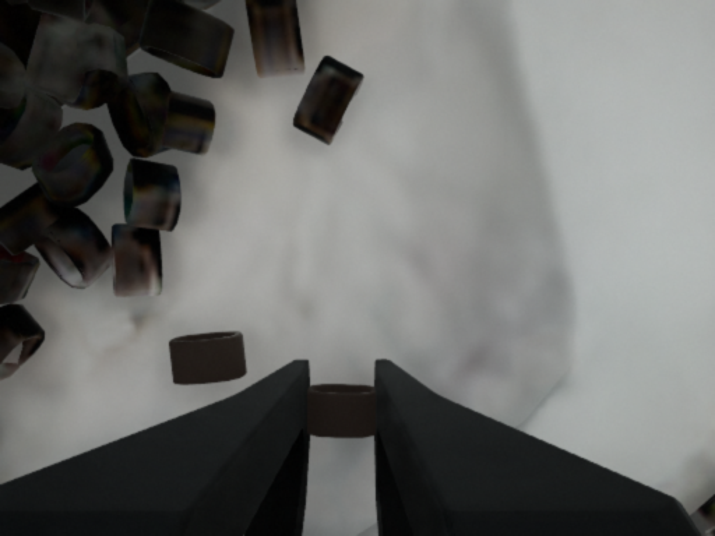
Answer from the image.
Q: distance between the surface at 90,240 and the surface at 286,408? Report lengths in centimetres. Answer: About 5.4 centimetres, straight-line.
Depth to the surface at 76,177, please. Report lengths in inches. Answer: Close to 4.3 inches.
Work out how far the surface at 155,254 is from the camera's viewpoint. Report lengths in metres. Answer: 0.117 metres.
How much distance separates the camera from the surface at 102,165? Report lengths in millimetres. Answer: Looks like 114 millimetres.
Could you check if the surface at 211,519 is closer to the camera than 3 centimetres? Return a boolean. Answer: false
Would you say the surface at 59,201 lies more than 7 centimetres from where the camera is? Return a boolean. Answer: true
